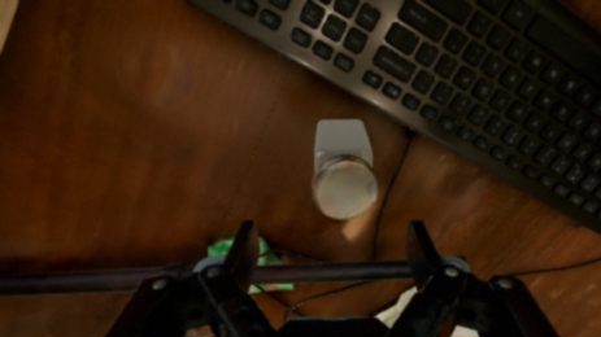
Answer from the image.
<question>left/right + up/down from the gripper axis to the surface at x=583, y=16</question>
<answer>Move 205 millimeters right and 104 millimeters up to align with the surface at x=583, y=16.</answer>
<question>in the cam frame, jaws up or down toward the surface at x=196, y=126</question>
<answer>Nudge it up.</answer>
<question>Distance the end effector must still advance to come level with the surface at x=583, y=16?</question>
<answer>Something like 152 millimeters.</answer>
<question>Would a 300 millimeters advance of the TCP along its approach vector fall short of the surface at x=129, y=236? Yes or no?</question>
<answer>No</answer>
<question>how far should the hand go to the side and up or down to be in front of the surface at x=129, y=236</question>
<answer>About 222 millimeters left and 111 millimeters down.</answer>
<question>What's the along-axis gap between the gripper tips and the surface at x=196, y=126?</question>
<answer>150 millimeters from the fingertips.</answer>
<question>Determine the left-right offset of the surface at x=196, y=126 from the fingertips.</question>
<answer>Roughly 127 millimeters left for the surface at x=196, y=126.</answer>
